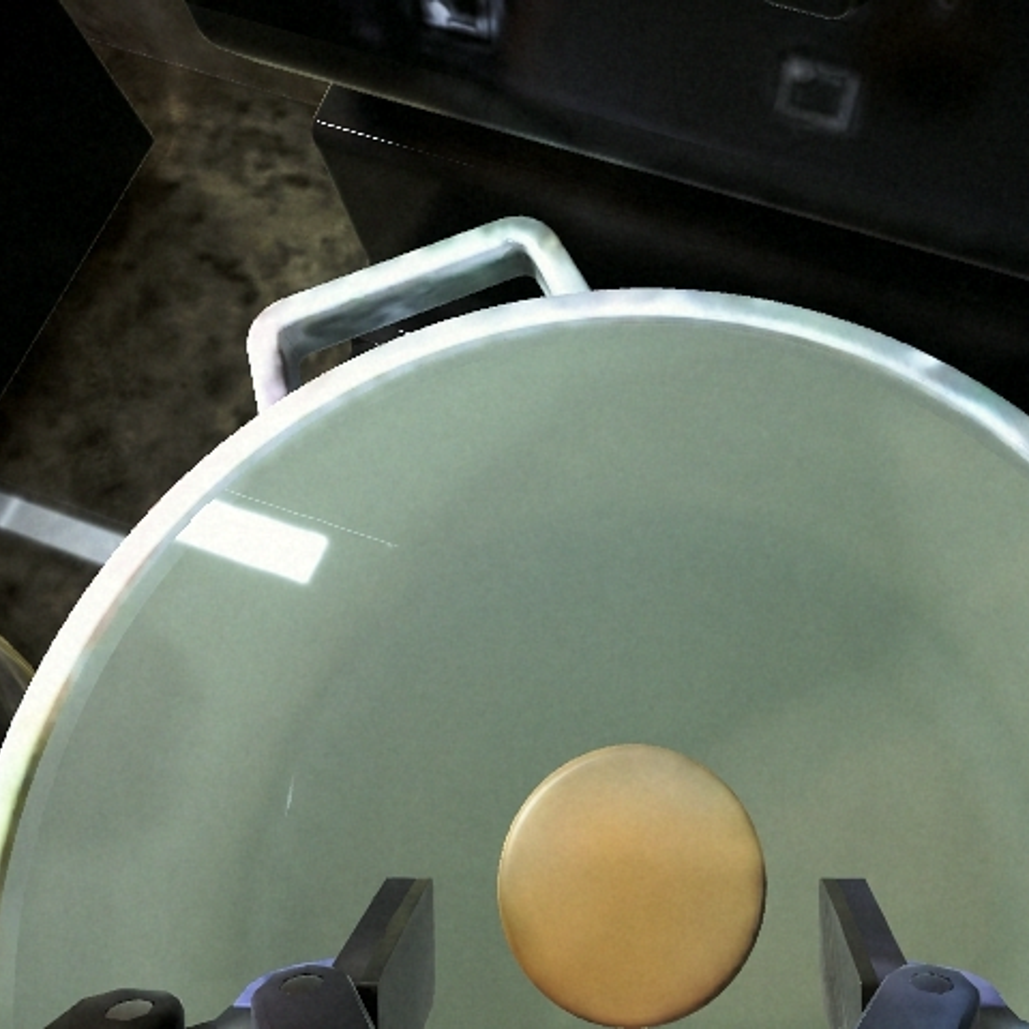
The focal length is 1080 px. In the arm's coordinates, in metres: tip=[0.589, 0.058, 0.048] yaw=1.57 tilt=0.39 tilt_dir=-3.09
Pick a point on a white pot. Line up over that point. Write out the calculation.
White pot: at (464, 262)
Spot straight below the gripper: (630, 918)
Error right in the picture ≈ -0.041 m
Error up in the picture ≈ 0.145 m
Picture right, in the arm's axes = (cos(yaw), sin(yaw)) = (cos(1.57), sin(1.57)) = (0.001, 1.000)
Picture up, in the arm's axes = (-sin(yaw), cos(yaw)) = (-1.000, 0.001)
Move = error right × picture right + error up × picture up = -0.041 × (0.001, 1.000) + 0.145 × (-1.000, 0.001) = (-0.145, -0.041) m
New position = tip + move = (0.589, 0.058) + (-0.145, -0.041) = (0.444, 0.017) m
Distance to move = √((-0.145)² + (-0.041)²) = 0.151 m
Lined up already (within 0.02 m)? 0.151 ≥ 0.02, so no
